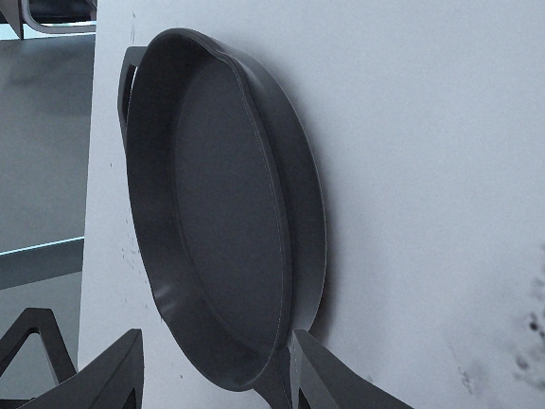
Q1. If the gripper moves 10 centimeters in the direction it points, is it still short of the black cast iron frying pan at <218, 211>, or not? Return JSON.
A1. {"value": true}

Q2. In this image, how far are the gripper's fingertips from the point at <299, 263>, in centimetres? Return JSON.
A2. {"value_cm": 14.1}

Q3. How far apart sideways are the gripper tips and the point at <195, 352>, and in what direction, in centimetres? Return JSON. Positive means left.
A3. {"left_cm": 1.6}

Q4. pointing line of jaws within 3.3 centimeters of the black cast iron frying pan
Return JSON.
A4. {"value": false}

